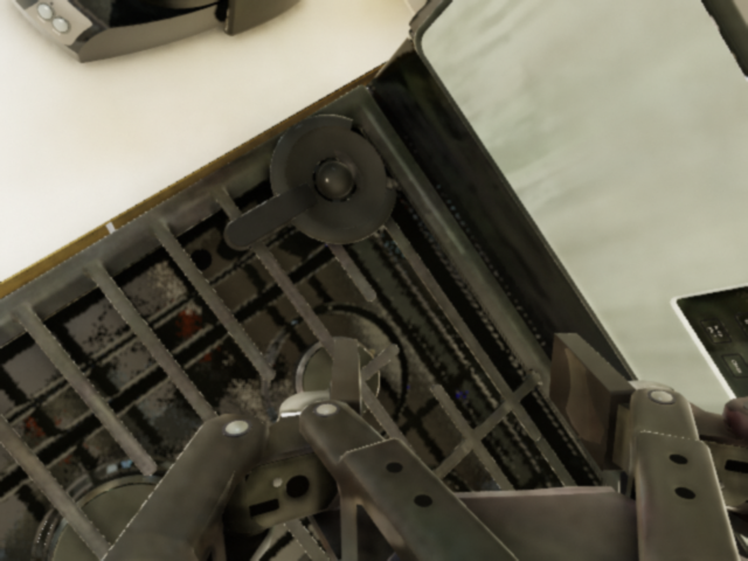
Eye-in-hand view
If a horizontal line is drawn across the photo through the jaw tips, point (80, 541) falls below it.
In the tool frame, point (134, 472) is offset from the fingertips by 0.202 metres to the left, 0.188 metres down and 0.215 metres forward.
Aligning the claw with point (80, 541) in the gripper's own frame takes 0.226 metres to the left and 0.212 metres down.
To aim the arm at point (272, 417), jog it 0.101 metres to the left and 0.170 metres down.
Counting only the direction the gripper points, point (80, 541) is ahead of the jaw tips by 0.170 metres.
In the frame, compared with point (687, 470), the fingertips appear higher.
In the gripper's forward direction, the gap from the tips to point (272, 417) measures 0.261 metres.
